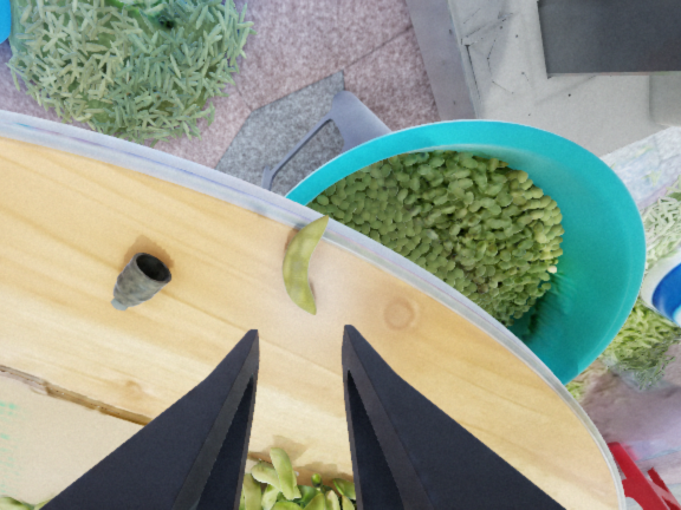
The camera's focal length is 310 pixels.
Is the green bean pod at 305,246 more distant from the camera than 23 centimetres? no
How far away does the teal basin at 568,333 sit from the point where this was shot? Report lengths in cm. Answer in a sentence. In this image, the depth of the teal basin at 568,333 is roughly 37.5 centimetres.
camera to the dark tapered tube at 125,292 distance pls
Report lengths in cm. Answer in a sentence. From where the picture was taken, the dark tapered tube at 125,292 is about 13.2 centimetres away.
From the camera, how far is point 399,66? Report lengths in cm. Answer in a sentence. The depth of point 399,66 is 76.9 centimetres.
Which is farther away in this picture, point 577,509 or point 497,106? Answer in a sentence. Between point 577,509 and point 497,106, the greater distance from the camera belongs to point 497,106.
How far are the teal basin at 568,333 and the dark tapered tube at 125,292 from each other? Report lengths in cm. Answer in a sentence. Taking depth into account, the teal basin at 568,333 and the dark tapered tube at 125,292 are 42.2 centimetres apart.
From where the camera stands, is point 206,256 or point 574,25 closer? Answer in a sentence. Comparing point 206,256 with point 574,25, the nearer to the camera is point 206,256.
